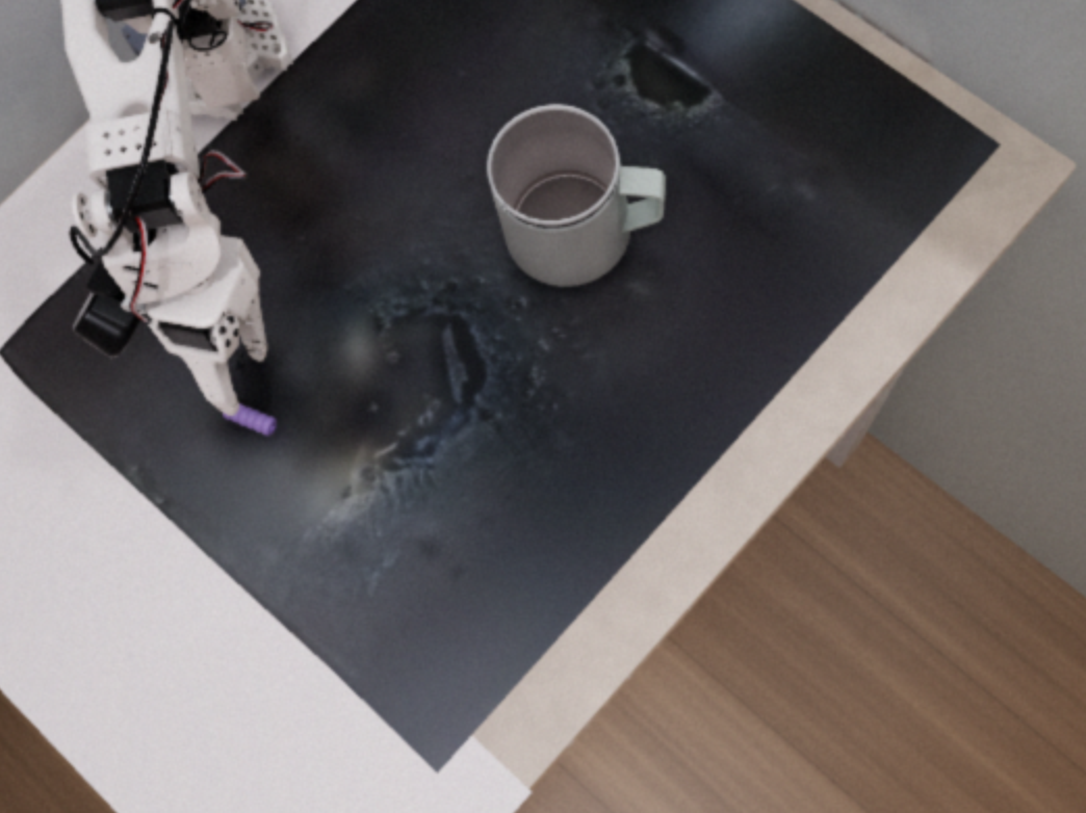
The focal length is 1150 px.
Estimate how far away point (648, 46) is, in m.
0.879
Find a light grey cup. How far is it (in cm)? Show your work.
Position in the image: (550, 163)
Endpoints: (501, 130), (624, 252)
Span in the image = sqrt((624 - 501)^2 + (252 - 130)^2) = 173 px
True span ≈ 12.3 cm
Distance from the camera = focal length * true span / span in the image = 1150 * 12.3 / 173 = 81.8 cm
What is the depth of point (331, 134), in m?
0.875
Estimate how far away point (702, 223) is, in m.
0.838
